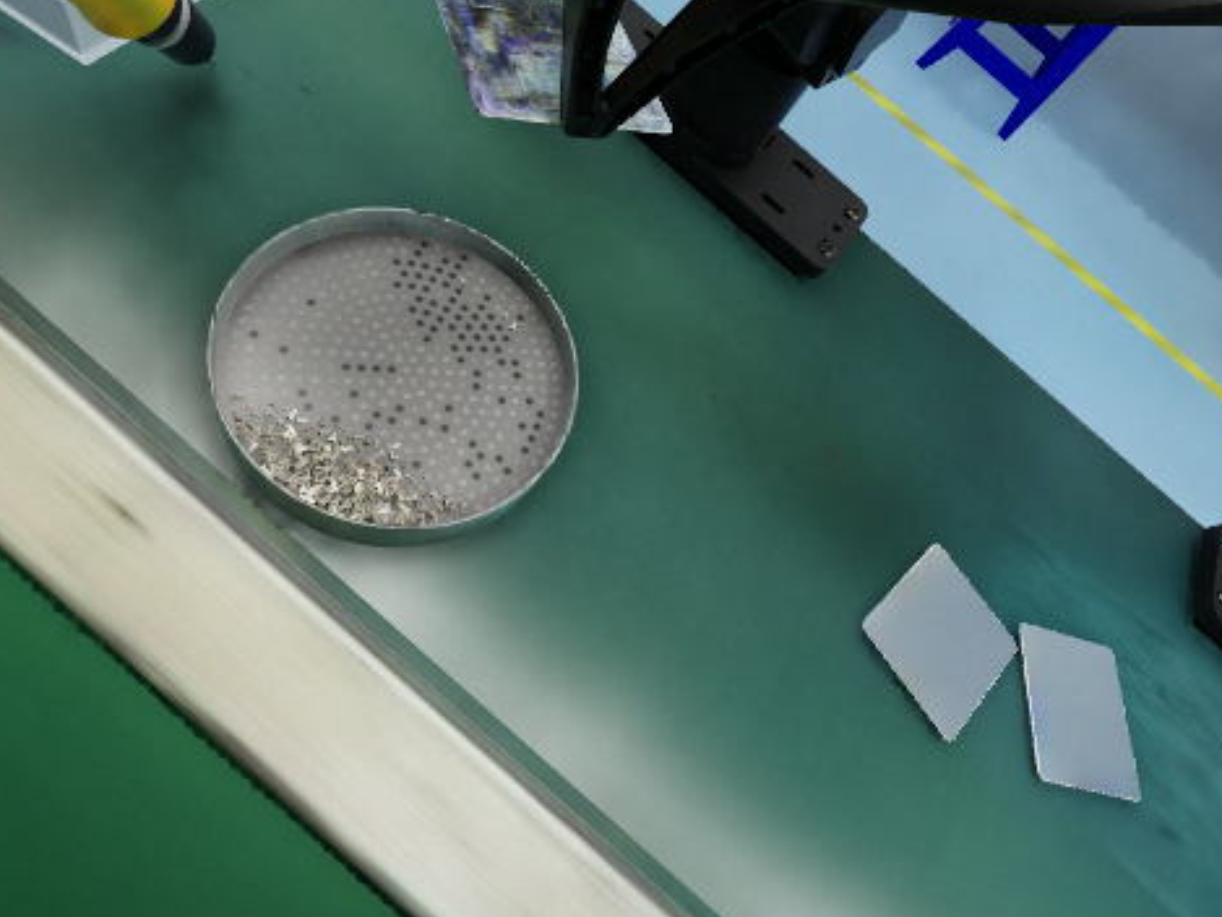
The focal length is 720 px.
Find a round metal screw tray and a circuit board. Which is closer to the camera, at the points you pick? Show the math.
Round metal screw tray: pixel (462, 392), depth ≈ 27.2 cm
Circuit board: pixel (475, 16), depth ≈ 21.3 cm
Depths: 21.3 < 27.2
Closer to the camera: circuit board
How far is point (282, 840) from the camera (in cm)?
21.1
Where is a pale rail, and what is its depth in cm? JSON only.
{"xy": [173, 564], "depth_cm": 22.1}
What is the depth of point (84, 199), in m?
0.264
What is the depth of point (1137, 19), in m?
0.063
